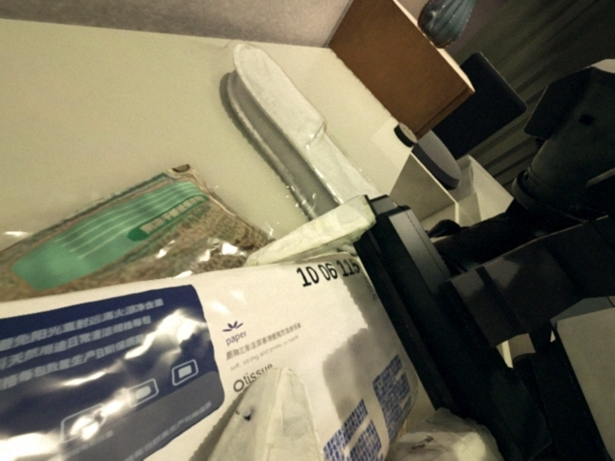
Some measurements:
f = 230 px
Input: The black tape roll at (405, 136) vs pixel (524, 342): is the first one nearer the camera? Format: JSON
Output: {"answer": true}
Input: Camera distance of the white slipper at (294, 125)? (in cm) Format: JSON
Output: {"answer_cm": 22.3}
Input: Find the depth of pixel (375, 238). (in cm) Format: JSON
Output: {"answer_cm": 13.2}
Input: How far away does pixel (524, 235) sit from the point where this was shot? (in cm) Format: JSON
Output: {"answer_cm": 12.0}
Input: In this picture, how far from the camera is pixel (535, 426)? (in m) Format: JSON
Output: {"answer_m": 0.090}
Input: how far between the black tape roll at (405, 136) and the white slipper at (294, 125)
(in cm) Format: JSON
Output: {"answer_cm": 38.9}
